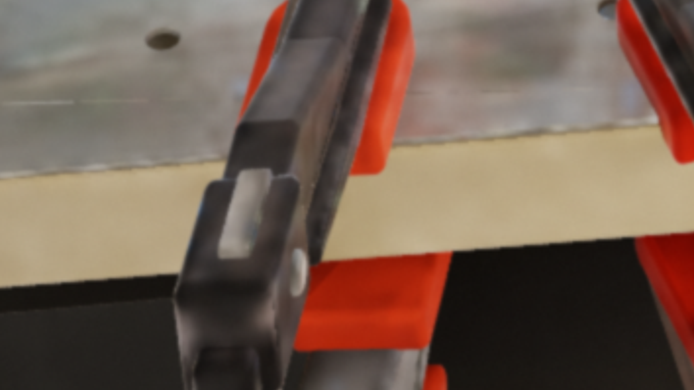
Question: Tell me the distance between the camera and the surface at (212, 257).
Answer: 79.4 cm.

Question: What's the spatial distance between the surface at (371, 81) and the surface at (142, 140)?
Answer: 4.4 cm.

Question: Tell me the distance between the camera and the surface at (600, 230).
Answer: 87.6 cm.

